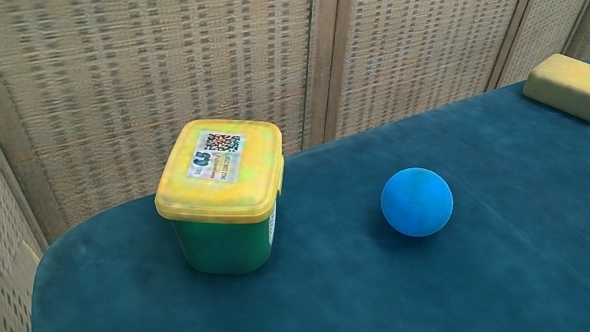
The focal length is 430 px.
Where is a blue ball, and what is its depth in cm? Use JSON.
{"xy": [423, 190], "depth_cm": 29.8}
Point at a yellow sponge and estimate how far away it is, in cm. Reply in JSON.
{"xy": [562, 78], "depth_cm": 46.9}
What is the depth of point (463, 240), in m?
0.33
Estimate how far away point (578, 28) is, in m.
1.32
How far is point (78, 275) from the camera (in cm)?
28.7
